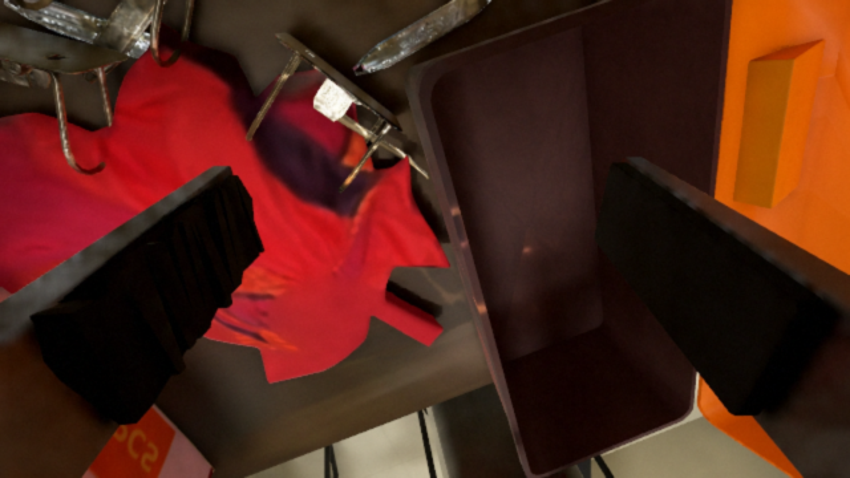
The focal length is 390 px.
Before grasping the surface at (x=397, y=47), what lateral and vertical alignment move is needed?
Approximately 18 millimetres left and 18 millimetres up.
How far must you still advance to be level with the metal clip @ (x=331, y=102)?
Still 201 millimetres.
Which horizontal and vertical shift centers the end effector on the surface at (x=840, y=57)?
The offset is 226 millimetres right and 18 millimetres up.
How far should the end effector advance along its axis to be level with the surface at (x=71, y=185)?
About 170 millimetres, forward only.
Looking down the gripper's axis, how far ahead of the tips is the surface at (x=397, y=47)?
Still 241 millimetres.
